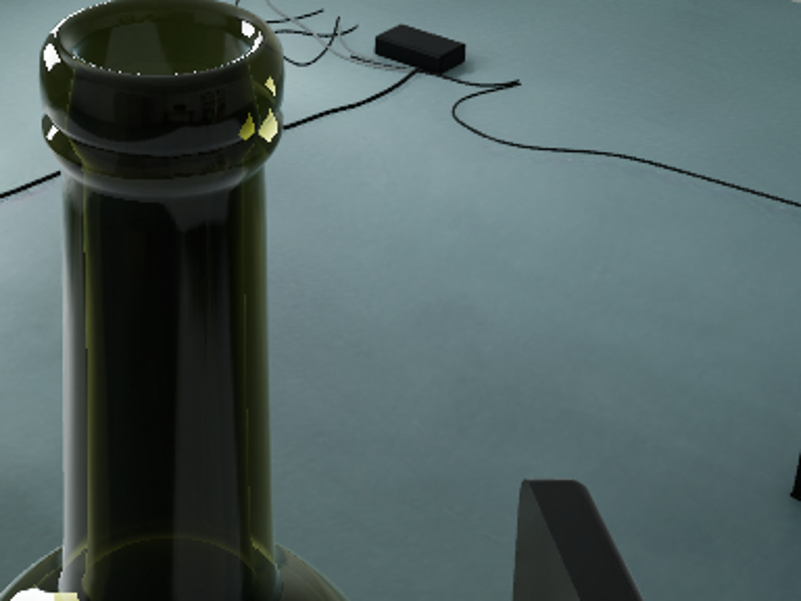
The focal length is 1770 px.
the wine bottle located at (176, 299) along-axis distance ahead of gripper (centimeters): 3.0
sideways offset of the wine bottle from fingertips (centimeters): 0.1 to the left
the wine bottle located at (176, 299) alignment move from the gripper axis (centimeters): 0.1 to the left; 1.5 up
